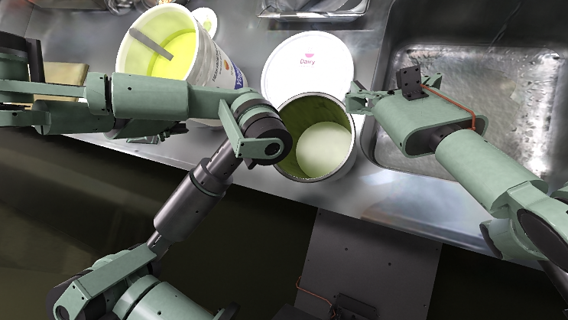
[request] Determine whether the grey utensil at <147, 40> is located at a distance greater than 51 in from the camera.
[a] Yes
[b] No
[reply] b
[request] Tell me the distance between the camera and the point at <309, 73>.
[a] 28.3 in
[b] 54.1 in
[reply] a
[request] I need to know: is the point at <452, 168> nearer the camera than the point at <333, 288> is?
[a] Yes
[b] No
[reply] a
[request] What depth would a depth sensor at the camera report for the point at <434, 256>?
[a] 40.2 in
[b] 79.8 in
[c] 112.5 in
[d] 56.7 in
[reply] a
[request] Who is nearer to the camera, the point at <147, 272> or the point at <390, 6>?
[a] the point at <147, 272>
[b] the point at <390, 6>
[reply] a
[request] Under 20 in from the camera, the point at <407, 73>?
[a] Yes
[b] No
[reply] a
